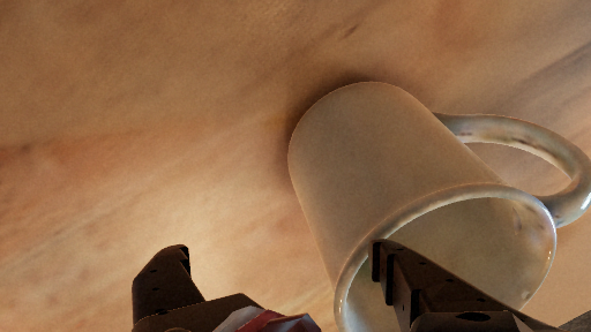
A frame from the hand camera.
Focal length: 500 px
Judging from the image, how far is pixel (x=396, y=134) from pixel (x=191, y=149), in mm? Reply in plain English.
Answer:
96 mm
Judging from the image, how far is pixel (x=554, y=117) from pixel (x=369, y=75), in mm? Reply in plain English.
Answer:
115 mm
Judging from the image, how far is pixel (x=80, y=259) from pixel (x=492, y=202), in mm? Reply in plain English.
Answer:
193 mm
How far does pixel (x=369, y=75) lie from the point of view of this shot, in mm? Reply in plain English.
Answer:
I'd say 228 mm.
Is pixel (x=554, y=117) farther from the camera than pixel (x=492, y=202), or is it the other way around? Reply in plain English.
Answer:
Pixel (x=554, y=117), I'd say.
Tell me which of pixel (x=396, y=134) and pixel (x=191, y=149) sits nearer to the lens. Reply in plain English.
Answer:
Pixel (x=396, y=134) is closer.
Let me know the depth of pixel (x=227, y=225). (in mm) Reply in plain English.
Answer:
The camera is 256 mm from pixel (x=227, y=225).
